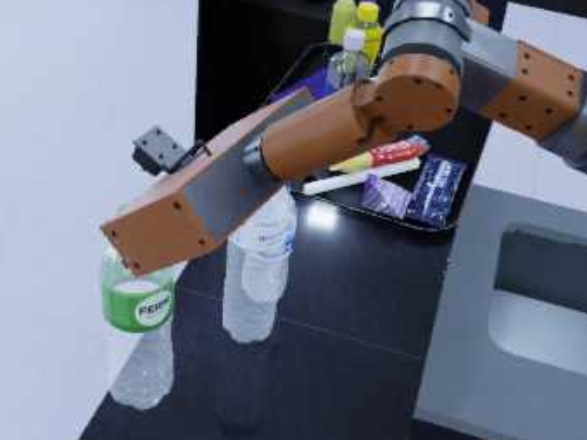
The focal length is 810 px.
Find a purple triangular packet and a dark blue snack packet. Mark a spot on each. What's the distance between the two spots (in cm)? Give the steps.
Purple triangular packet: pixel (377, 194), depth ≈ 111.2 cm
Dark blue snack packet: pixel (448, 171), depth ≈ 119.4 cm
Offset in the image plane ≈ 12.2 cm
Depth offset = 119.4 − 111.2 = 8.2 cm
Total distance = √(offset in the image plane² + depth offset²) = √(12.2² + 8.2²) = 14.7 cm
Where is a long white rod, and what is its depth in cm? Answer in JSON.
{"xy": [327, 180], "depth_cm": 113.9}
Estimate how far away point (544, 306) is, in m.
1.689
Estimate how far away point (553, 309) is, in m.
1.683
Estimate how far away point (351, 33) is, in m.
1.175
